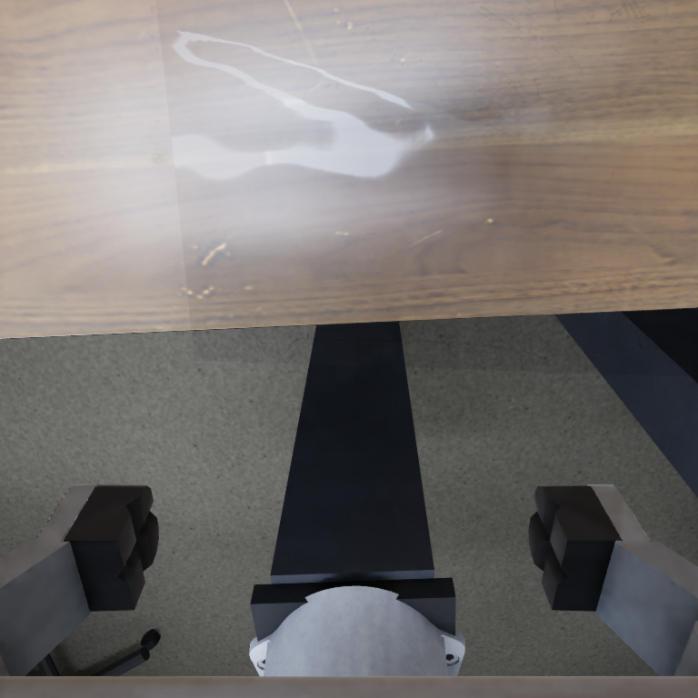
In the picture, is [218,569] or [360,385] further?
[218,569]

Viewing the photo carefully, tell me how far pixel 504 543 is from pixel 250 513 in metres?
0.711

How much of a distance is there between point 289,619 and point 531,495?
1.196 metres

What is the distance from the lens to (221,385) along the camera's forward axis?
141.7 centimetres

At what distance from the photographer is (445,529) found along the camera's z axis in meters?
1.599

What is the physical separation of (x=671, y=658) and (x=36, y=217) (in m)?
0.390

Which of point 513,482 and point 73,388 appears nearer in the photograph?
point 73,388

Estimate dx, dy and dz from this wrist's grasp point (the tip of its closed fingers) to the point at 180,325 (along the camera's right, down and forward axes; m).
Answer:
(-0.114, -0.049, 0.273)

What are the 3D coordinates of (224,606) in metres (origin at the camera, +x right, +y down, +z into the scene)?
(-0.377, 0.778, 1.749)

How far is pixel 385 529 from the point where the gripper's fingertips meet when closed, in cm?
43.7

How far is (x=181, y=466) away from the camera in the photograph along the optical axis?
5.006 feet

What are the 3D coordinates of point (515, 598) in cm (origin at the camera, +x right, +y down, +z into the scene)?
(49.1, 73.5, 170.7)

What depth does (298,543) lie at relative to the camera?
0.527 meters

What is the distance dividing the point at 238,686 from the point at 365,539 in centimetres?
47.8

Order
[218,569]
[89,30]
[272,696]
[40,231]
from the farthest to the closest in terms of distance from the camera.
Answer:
1. [218,569]
2. [40,231]
3. [89,30]
4. [272,696]

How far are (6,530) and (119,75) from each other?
1690 mm

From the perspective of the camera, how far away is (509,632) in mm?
1769

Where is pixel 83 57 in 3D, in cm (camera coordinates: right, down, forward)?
(-14.9, -16.3, 32.4)

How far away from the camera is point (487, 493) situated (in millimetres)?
1542

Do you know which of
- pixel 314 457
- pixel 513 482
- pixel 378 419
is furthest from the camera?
pixel 513 482

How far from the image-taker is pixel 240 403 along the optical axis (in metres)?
1.438

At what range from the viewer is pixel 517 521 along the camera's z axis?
158.0cm

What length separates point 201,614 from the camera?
1767 mm

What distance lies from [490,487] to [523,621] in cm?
52.5

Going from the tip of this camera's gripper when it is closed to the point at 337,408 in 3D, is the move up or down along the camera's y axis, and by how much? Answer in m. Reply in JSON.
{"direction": "down", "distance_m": 0.043}

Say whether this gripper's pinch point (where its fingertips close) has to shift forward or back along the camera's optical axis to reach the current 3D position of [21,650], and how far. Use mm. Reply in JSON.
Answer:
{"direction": "back", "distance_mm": 25}

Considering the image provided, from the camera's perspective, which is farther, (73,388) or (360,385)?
(73,388)
